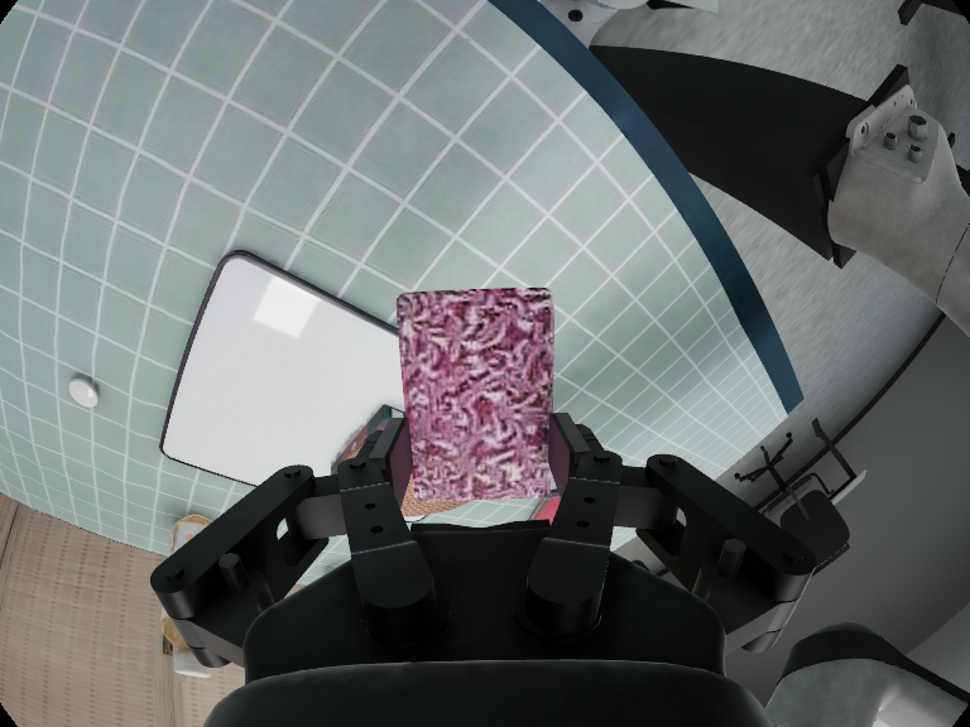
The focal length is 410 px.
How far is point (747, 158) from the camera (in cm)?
35.6
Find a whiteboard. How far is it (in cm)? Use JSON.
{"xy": [255, 331], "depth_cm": 23.4}
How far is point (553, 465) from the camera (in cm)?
14.4
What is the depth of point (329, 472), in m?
0.347
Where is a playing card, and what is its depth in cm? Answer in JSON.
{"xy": [490, 444], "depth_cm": 15.6}
